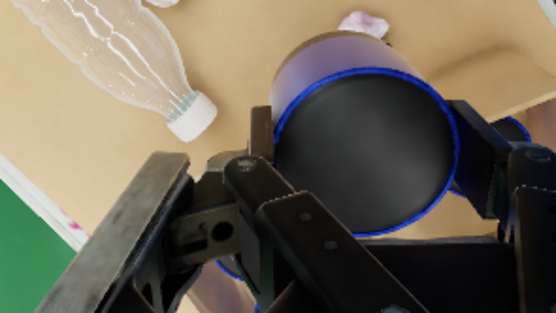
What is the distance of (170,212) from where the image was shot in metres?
0.107

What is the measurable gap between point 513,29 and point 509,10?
0.045 feet

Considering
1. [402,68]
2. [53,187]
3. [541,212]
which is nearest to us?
[541,212]

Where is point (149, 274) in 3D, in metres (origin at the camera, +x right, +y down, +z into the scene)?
(-0.025, 0.022, 0.099)

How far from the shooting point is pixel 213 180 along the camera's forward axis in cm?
12.6

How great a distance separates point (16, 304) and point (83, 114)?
223 mm

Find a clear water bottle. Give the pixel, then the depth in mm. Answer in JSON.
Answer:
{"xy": [112, 38], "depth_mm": 270}

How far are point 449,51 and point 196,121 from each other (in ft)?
0.584

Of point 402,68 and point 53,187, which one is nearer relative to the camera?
point 402,68

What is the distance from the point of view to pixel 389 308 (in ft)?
0.250

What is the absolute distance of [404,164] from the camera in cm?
15.6

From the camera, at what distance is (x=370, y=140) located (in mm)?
151

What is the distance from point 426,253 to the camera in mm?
97

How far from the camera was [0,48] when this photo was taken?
12.93 inches

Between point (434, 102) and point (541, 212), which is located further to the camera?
point (434, 102)

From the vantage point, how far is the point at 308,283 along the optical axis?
8.6 centimetres

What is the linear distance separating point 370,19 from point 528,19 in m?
0.106

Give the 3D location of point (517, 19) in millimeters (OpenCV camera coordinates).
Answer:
(159, -92, 322)
